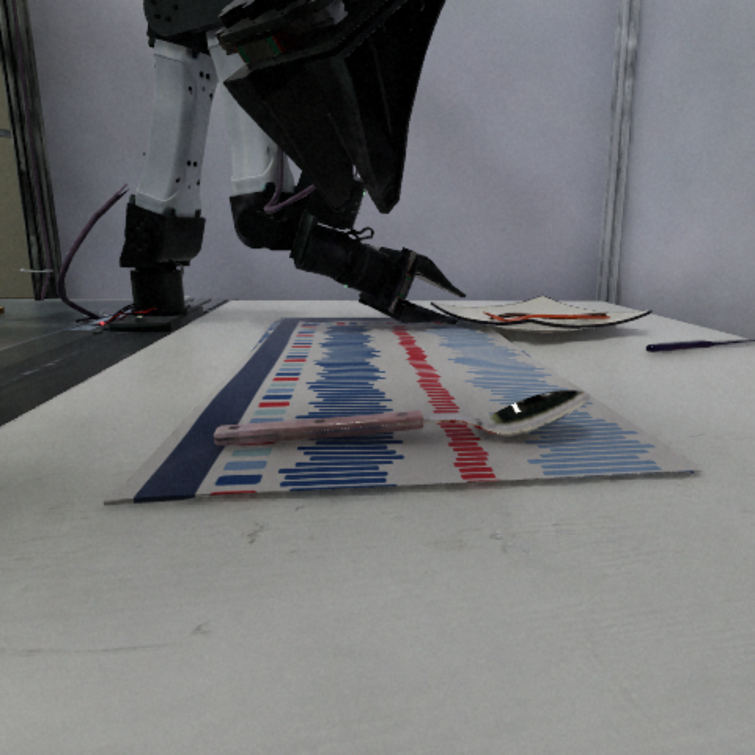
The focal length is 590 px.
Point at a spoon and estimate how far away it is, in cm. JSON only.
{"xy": [540, 408], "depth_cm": 36.6}
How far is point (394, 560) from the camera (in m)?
0.217
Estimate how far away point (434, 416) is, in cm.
34.4
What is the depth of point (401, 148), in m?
0.299
